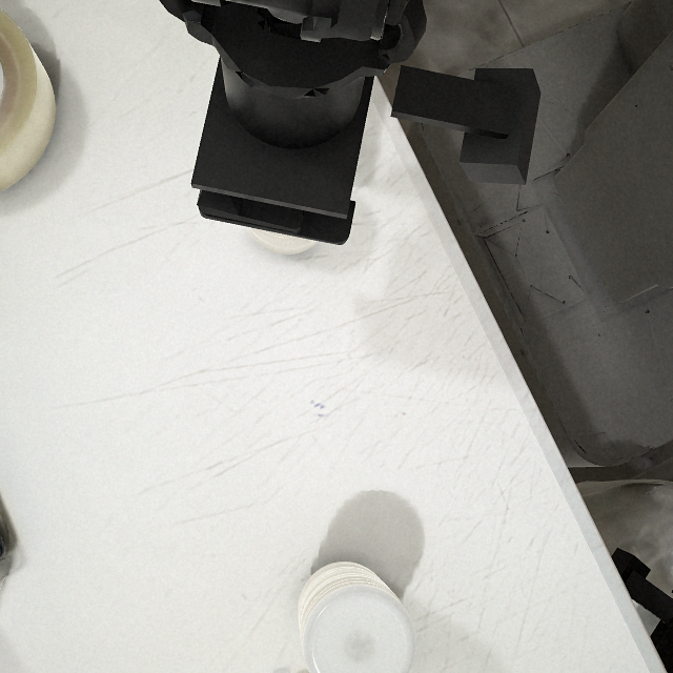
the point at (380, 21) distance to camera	0.260 metres
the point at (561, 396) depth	1.066 metres
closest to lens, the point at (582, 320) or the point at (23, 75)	the point at (23, 75)
